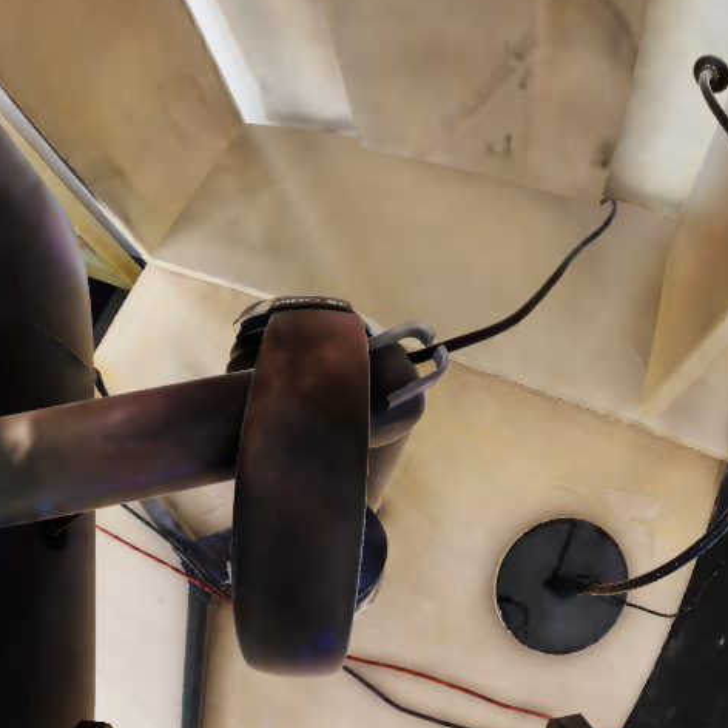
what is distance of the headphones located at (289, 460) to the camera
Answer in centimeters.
Seen from the camera, the headphones located at (289, 460) lies at a depth of 17.1 cm.
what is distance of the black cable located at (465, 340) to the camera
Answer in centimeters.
Seen from the camera, the black cable located at (465, 340) lies at a depth of 24.2 cm.
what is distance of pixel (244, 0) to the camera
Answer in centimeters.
Seen from the camera, pixel (244, 0) lies at a depth of 50.6 cm.
